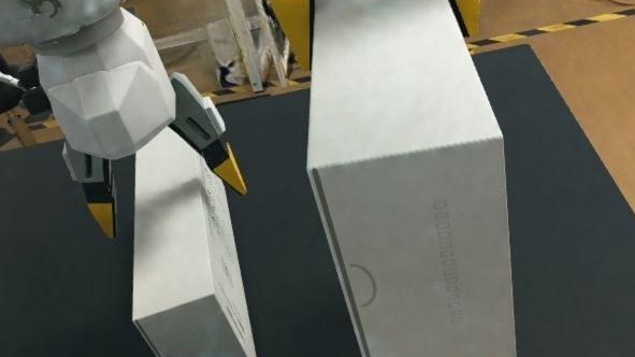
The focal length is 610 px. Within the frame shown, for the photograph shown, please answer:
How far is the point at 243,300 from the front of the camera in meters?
0.56

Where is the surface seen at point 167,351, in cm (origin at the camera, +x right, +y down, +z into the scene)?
(-11.1, 12.8, 45.2)

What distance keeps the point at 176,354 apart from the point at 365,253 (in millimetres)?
291

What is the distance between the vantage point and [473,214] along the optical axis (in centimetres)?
20.2

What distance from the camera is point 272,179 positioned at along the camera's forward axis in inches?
28.03

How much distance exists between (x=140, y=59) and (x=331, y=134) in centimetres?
25.3

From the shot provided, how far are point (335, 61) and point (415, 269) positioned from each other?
88 millimetres

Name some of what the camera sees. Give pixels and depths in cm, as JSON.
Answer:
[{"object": "long white box", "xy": [395, 197], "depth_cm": 19.8}]

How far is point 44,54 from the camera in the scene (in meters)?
0.39

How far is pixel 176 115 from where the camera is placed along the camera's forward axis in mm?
488

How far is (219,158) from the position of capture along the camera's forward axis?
0.52 meters

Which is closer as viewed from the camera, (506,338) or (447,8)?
(506,338)

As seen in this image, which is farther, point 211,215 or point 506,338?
point 211,215

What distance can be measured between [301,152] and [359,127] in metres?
0.54

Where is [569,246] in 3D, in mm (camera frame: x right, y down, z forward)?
(218, 59, 536)

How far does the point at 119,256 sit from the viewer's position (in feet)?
2.18

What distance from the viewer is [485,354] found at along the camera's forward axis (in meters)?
0.25

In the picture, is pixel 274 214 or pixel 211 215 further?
pixel 274 214
